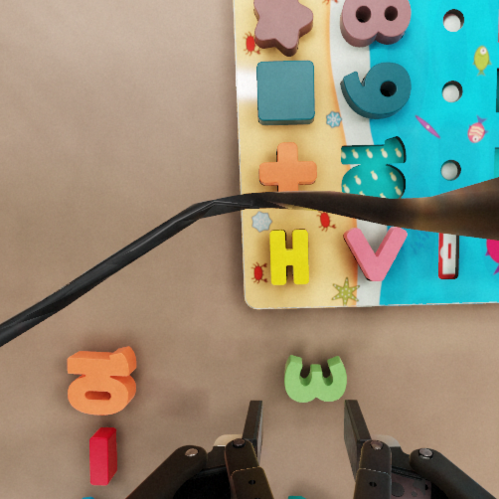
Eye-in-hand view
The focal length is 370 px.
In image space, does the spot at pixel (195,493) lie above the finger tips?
no
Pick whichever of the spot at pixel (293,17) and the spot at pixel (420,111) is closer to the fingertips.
the spot at pixel (420,111)
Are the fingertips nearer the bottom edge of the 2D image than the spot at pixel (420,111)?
yes
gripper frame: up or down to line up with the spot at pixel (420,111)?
up
